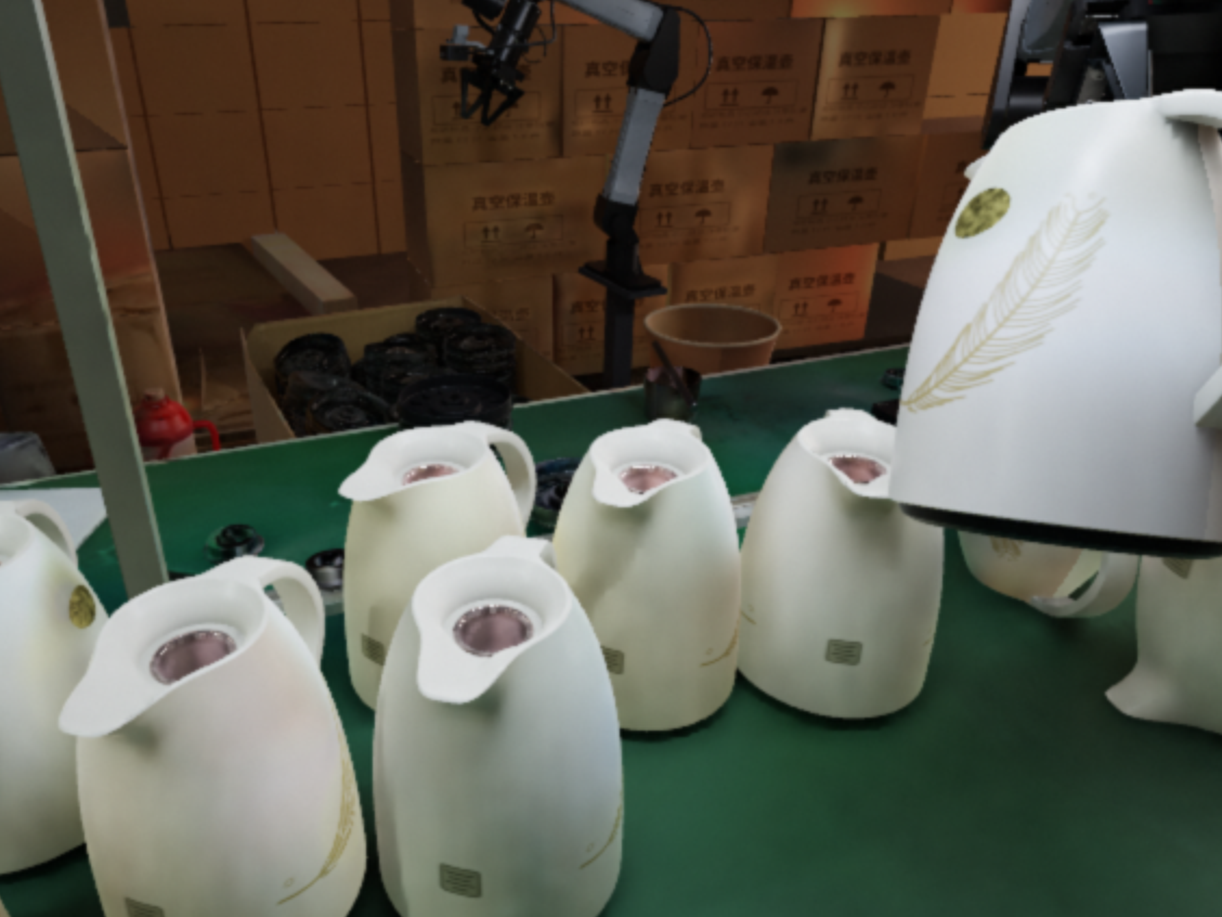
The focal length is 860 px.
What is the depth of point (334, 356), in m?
1.582
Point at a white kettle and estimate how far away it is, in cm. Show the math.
Location: (1110, 330)
Edges: (1085, 548), (1160, 95)
Size in pixels = √((1160 - 1085)² + (548 - 95)²) = 459 px
Physical size ≈ 19.9 cm
Distance = focal length · physical size / size in pixels = 860 · 19.9 / 459 = 37.3 cm
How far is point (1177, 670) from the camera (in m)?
0.614
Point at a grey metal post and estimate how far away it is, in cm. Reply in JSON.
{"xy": [81, 285], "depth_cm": 62.0}
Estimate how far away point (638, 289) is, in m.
1.590
